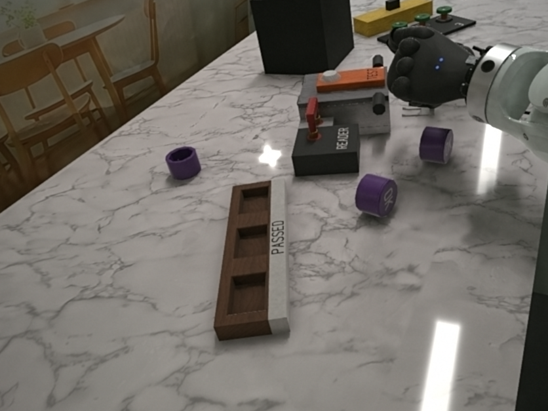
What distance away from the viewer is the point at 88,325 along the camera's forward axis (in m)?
0.514

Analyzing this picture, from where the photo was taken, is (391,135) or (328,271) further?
(391,135)

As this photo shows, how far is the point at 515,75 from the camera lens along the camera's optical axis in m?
0.439

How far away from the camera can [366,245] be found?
1.729 ft

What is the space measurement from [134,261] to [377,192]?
293mm

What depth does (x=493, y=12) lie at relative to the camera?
1.021 m

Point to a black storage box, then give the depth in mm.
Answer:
(309, 37), 876 mm

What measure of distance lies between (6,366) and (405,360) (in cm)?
38.1

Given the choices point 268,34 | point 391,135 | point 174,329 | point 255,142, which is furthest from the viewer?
point 268,34

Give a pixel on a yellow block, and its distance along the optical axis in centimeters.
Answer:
(416, 4), 104.8 centimeters

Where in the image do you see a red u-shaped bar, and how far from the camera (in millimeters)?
(313, 119), 645 millimeters

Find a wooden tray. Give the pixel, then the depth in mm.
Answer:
[261, 276], 498 mm

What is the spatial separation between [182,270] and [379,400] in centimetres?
26.3

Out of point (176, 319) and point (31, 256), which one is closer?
point (176, 319)

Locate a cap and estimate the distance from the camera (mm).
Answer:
(177, 164), 688 mm

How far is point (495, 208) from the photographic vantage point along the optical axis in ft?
1.749

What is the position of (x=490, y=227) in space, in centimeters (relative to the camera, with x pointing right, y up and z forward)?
(23.1, -2.4, 51.1)

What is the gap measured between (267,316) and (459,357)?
0.168 meters

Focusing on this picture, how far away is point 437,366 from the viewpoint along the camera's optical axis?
0.399 m

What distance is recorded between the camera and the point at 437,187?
0.582 metres

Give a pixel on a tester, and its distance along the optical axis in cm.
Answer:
[341, 100], 68.4 cm

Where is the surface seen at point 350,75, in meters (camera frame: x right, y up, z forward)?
(0.114, 0.194, 0.716)

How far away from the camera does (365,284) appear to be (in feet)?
1.587
